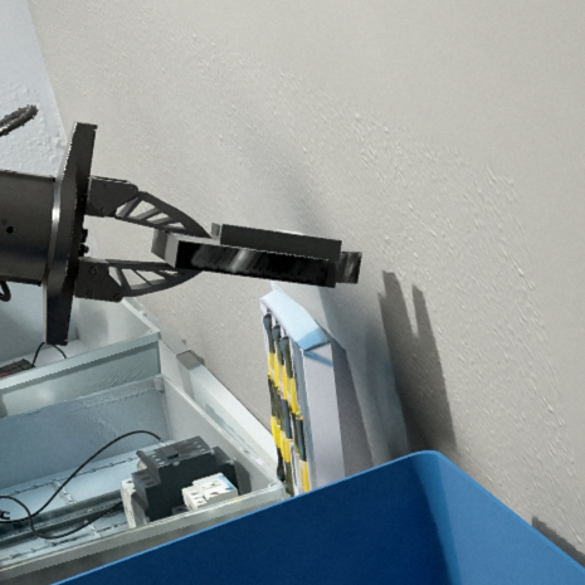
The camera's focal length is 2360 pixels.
Estimate how far from the lens the rectangular box @ (296,318) is.
6.3 feet

In terms of depth, which comes first from the camera: pixel (268,240) or pixel (242,479)?
pixel (268,240)

quick q: pixel (150,529) farther from cam than pixel (575,568)?
yes

closer one? pixel (69,302) / pixel (279,334)
pixel (69,302)

Estimate how far from the lens pixel (214,437) is.
7.1 feet

